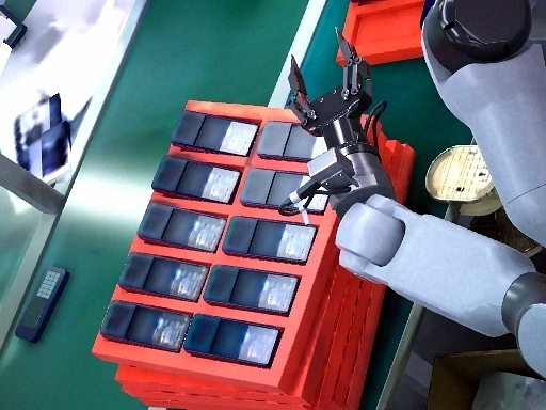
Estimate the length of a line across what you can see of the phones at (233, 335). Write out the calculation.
True size ≈ 5.5 cm
Opposite edges: (228, 361), (237, 320)
Size in the image = √((237 - 228)² + (361 - 320)²) = 42 px
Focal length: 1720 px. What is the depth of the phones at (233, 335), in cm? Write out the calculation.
Depth = focal length · true size / size in the image = 1720 · 5.5 / 42 = 225.2 cm
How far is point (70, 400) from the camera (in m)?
2.580
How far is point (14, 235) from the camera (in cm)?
284.3
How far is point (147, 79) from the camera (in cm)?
282.1
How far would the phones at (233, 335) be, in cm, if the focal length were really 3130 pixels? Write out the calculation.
Depth = focal length · true size / size in the image = 3130 · 5.5 / 42 = 409.9 cm
